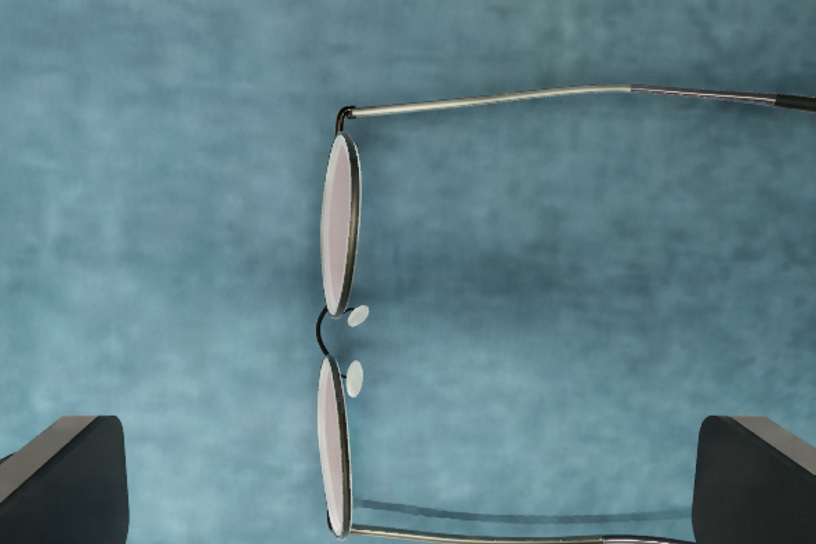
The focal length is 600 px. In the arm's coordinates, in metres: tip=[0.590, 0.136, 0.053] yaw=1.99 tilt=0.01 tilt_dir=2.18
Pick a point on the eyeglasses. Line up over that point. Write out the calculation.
Eyeglasses: at (338, 280)
Going straight down, the gripper lands at: (386, 304)
Offset right in the picture ≈ -0.014 m
Offset up in the picture ≈ 0.015 m
Picture right, in the arm's axes = (cos(yaw), sin(yaw)) = (cos(1.99), sin(1.99)) = (-0.407, 0.913)
Picture up, in the arm's axes = (-sin(yaw), cos(yaw)) = (-0.913, -0.407)
Move = offset right × picture right + offset up × picture up = -0.014 × (-0.407, 0.913) + 0.015 × (-0.913, -0.407) = (-0.008, -0.019) m
Goal = tip + move = (0.590, 0.136) + (-0.008, -0.019) = (0.582, 0.117) m
Distance to move = √((-0.008)² + (-0.019)²) = 0.021 m
Lined up already (within 0.02 m)? 0.021 ≥ 0.02, so no
